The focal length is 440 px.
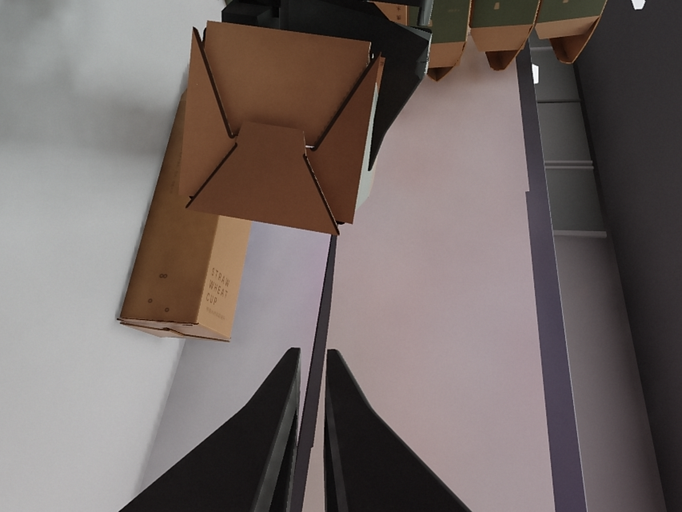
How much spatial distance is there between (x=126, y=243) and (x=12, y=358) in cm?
11.4

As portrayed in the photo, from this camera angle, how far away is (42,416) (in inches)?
10.41

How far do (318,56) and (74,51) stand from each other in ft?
0.687

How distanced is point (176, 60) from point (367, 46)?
0.299 m

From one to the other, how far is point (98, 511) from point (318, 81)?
1.109ft

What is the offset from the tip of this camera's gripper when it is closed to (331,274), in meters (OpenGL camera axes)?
(-0.003, 0.011, -0.320)

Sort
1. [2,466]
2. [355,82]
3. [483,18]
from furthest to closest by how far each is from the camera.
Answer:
[483,18]
[2,466]
[355,82]

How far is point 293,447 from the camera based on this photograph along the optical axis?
0.327 feet

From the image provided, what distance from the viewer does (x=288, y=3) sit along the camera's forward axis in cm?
19.5

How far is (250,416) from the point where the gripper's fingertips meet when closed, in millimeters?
42

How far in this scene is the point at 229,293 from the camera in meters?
0.370

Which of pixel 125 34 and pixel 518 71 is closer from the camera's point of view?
pixel 125 34

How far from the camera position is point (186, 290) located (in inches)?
12.87

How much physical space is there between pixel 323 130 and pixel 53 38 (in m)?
0.211

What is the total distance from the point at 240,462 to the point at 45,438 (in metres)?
0.278

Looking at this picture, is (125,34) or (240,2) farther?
(125,34)

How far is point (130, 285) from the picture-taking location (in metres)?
0.336

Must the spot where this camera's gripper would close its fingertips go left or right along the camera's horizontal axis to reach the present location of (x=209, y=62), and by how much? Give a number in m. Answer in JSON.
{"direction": "left", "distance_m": 0.041}

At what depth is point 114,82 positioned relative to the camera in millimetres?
314

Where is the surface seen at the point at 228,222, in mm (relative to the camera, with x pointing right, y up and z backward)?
(-93, 28, -361)

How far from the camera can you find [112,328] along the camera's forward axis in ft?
1.056

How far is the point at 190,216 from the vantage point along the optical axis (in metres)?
0.350

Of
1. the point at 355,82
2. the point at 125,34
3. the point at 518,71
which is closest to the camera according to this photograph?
the point at 355,82

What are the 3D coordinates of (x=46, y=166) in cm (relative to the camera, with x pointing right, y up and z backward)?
(-17.6, 5.3, -26.0)

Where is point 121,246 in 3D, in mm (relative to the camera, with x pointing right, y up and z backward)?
(-165, 8, -328)

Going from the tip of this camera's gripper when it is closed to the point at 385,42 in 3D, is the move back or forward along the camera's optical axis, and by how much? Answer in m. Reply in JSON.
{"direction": "forward", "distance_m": 0.084}

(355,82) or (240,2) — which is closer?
(355,82)
